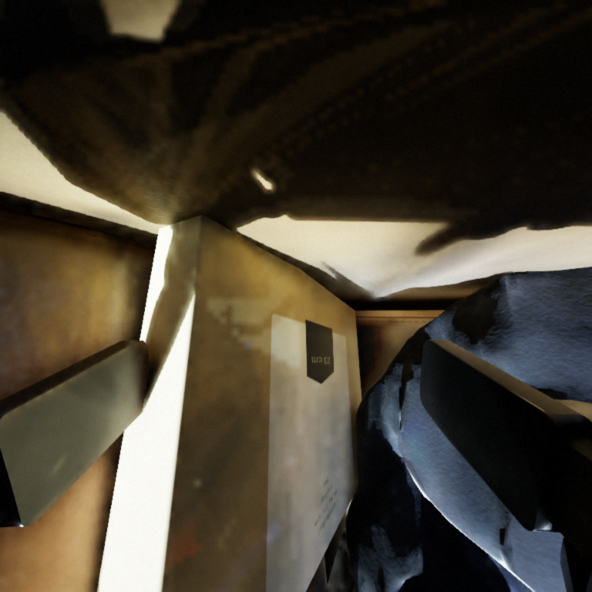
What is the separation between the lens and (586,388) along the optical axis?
0.109 m

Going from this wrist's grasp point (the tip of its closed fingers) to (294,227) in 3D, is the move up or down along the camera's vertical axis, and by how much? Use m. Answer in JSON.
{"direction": "up", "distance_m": 0.048}

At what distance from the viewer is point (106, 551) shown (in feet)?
0.211

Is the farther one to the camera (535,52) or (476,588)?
(476,588)

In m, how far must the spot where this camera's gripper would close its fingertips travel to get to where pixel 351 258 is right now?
0.064

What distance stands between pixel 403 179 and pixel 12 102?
0.270 ft

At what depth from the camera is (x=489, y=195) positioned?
0.220 feet

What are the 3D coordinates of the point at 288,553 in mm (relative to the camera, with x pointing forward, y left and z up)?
(100, 3, -110)

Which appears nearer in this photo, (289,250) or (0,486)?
(0,486)

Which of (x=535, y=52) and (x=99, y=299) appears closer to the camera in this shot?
(x=535, y=52)

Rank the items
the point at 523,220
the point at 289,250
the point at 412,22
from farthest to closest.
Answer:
the point at 289,250 → the point at 523,220 → the point at 412,22

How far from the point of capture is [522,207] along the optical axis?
73mm

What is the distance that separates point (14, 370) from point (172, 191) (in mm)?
65

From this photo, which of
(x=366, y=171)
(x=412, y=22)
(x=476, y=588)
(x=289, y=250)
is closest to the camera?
(x=412, y=22)

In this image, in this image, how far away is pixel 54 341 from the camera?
7.1 cm

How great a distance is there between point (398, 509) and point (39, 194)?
244 millimetres

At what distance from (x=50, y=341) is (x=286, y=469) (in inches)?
4.04

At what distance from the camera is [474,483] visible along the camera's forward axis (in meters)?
0.126

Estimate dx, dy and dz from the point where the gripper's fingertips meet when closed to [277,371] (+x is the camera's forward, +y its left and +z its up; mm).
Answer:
(23, 6, -15)

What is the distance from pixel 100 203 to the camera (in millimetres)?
74

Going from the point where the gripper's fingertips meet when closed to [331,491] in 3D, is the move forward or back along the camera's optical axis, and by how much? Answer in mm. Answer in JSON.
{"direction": "forward", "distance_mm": 61}

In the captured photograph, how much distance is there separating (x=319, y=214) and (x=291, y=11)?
0.165 feet

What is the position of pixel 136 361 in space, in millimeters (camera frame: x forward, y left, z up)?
(68, 47, -19)

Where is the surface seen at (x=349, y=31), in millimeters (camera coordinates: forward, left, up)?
(33, -8, 37)

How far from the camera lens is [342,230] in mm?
91

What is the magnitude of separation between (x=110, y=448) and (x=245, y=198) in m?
0.089

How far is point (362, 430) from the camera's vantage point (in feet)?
0.649
